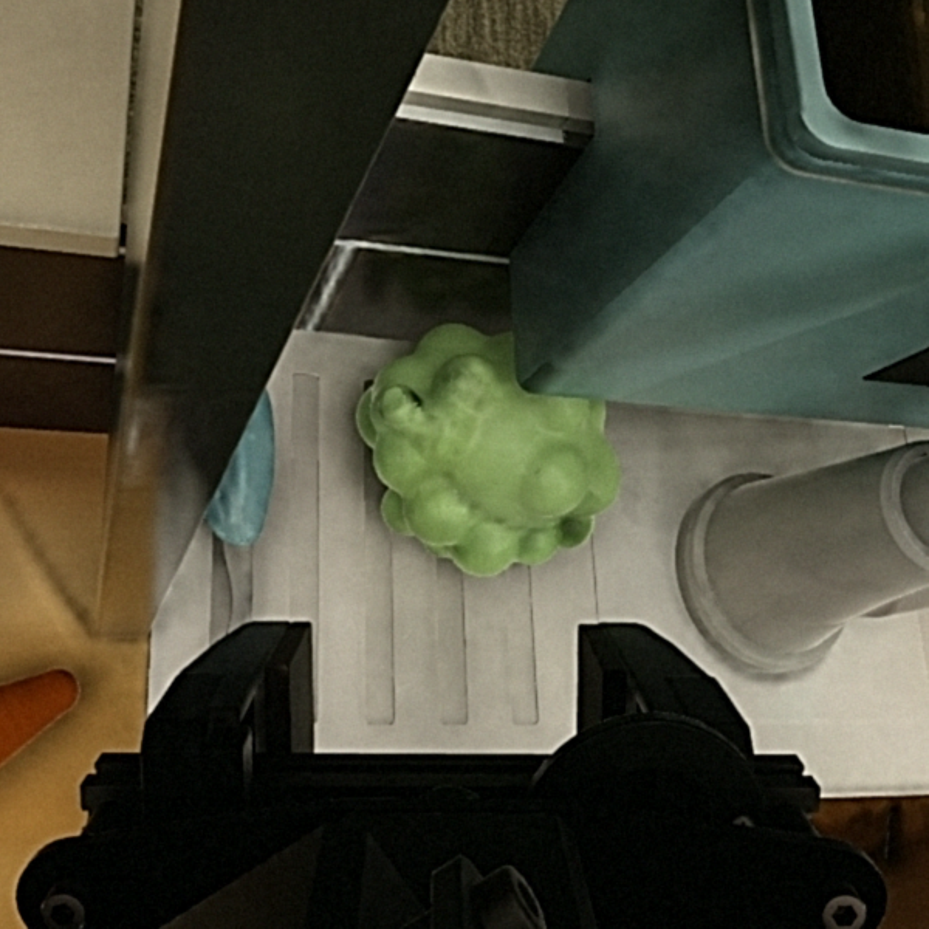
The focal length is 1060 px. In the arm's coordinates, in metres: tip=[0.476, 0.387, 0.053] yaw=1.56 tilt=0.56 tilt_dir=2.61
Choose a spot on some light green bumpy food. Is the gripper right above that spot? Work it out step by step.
Light green bumpy food: pixel (513, 494)
Where the gripper would land: (366, 703)
Offset right in the picture ≈ 0.023 m
Offset up in the picture ≈ 0.041 m
Picture right, in the arm's axes = (cos(yaw), sin(yaw)) = (cos(1.56), sin(1.56)) = (0.011, 1.000)
Picture up, in the arm's axes = (-sin(yaw), cos(yaw)) = (-1.000, 0.011)
Move = offset right · picture right + offset up · picture up = 0.023 · (0.011, 1.000) + 0.041 · (-1.000, 0.011) = (-0.041, 0.023) m
Goal = tip + move = (0.476, 0.387) + (-0.041, 0.023) = (0.435, 0.410) m
Length of the move = √((-0.041)² + 0.023²) = 0.047 m
Lined up (within 0.02 m)? 0.047 ≥ 0.02, so no
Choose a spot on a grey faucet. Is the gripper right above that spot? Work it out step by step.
Grey faucet: pixel (853, 547)
Where the gripper would land: (366, 703)
Offset right in the picture ≈ 0.093 m
Offset up in the picture ≈ 0.031 m
Picture right, in the arm's axes = (cos(yaw), sin(yaw)) = (cos(1.56), sin(1.56)) = (0.011, 1.000)
Picture up, in the arm's axes = (-sin(yaw), cos(yaw)) = (-1.000, 0.011)
Move = offset right · picture right + offset up · picture up = 0.093 · (0.011, 1.000) + 0.031 · (-1.000, 0.011) = (-0.030, 0.093) m
Goal = tip + move = (0.476, 0.387) + (-0.030, 0.093) = (0.446, 0.480) m
Length of the move = √((-0.030)² + 0.093²) = 0.098 m
Lined up (within 0.02 m)? 0.098 ≥ 0.02, so no
